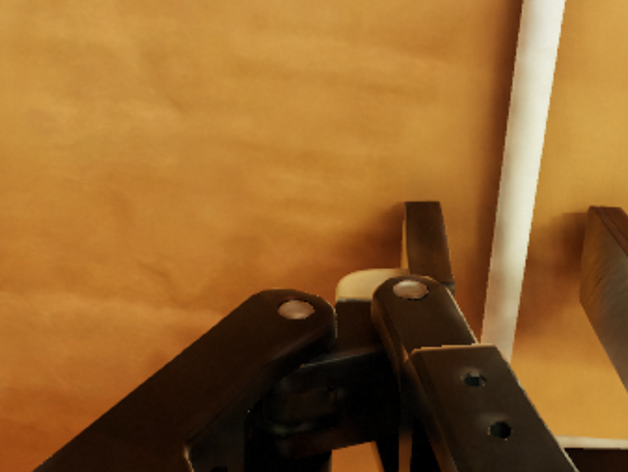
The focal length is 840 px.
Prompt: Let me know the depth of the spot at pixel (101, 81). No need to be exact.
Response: 0.16 meters

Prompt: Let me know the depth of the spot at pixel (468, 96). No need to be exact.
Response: 0.15 meters

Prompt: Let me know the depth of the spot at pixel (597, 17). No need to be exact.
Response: 0.14 meters

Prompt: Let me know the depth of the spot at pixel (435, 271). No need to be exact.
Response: 0.14 meters

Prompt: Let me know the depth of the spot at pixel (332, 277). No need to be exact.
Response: 0.18 meters

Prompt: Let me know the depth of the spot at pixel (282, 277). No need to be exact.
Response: 0.18 meters

